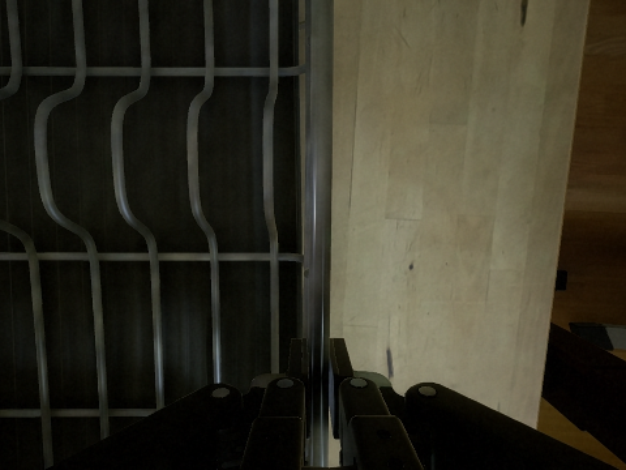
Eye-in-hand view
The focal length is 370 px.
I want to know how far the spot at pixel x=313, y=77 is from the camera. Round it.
It's roughly 4 inches from the lens.
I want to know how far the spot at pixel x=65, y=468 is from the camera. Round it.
It's roughly 3 inches from the lens.
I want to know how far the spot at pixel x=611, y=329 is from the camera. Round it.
It's roughly 46 inches from the lens.
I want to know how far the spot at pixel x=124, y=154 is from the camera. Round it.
It's roughly 8 inches from the lens.
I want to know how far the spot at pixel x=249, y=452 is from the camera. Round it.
It's roughly 3 inches from the lens.
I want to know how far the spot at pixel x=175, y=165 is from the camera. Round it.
It's roughly 8 inches from the lens.
